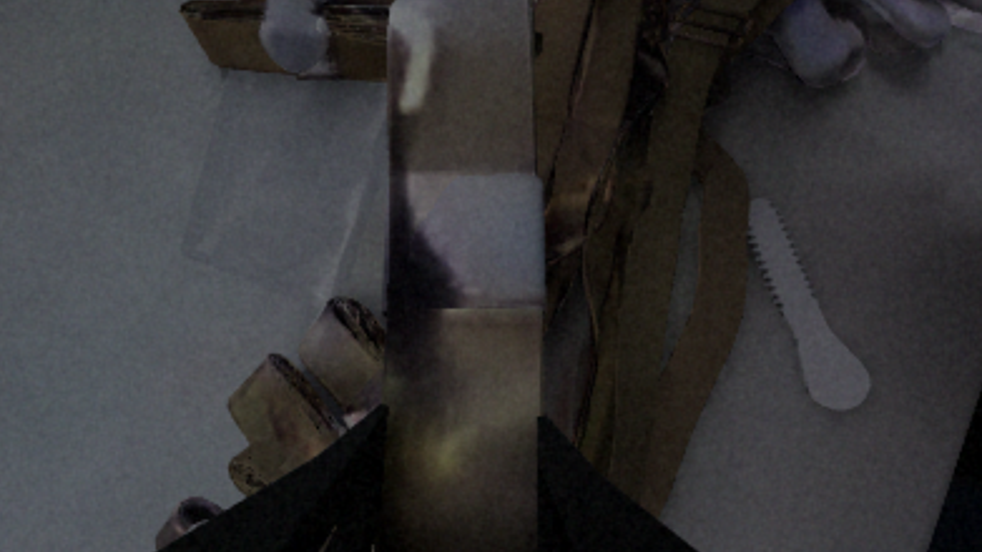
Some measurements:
Question: In this image, how far are the gripper's fingertips from the beige strap at (x=641, y=377) (cm)?
Answer: 22.6cm

Question: From fingertips to the flat clear plastic bag at (x=244, y=217), what's the distance (cm)?
Answer: 30.4cm

Question: How far is the fingertip position from the flat serrated strip at (x=789, y=279) (cm)?
Answer: 34.5cm

